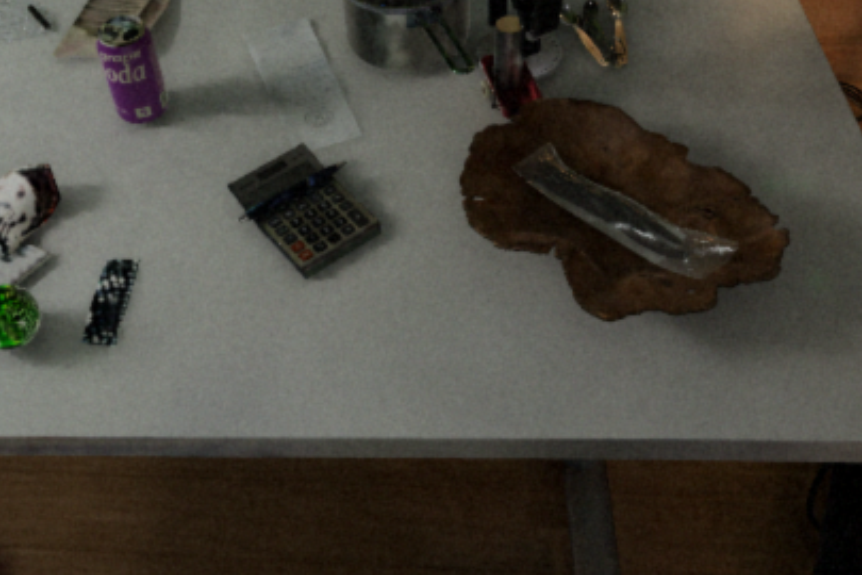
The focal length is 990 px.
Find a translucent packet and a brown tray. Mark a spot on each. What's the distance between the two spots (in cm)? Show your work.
Translucent packet: at (637, 233), depth ≈ 94.7 cm
Brown tray: at (648, 177), depth ≈ 101.6 cm
Offset across the image ≈ 6.4 cm
Depth offset = 101.6 − 94.7 = 6.9 cm
Straight-line distance = √(offset across the image² + depth offset²) = √(6.4² + 6.9²) = 9.4 cm
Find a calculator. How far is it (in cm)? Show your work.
Pixel: (313, 237)
Edges: (279, 250), (359, 200)
Apparent size = √((359 − 279)² + (250 − 200)²) = 94 px
Actual size ≈ 10.3 cm
Distance from the camera = focal length × actual size / apparent size = 990 × 10.3 / 94 = 108.5 cm
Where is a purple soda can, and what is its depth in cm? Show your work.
Pixel: (124, 60)
Edges: (117, 17), (147, 121)
Apparent size = √((147 − 117)² + (121 − 17)²) = 108 px
Actual size ≈ 12.7 cm
Distance from the camera = focal length × actual size / apparent size = 990 × 12.7 / 108 = 116.4 cm
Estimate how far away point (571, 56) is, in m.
1.20
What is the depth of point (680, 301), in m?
0.87
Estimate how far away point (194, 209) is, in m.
1.09
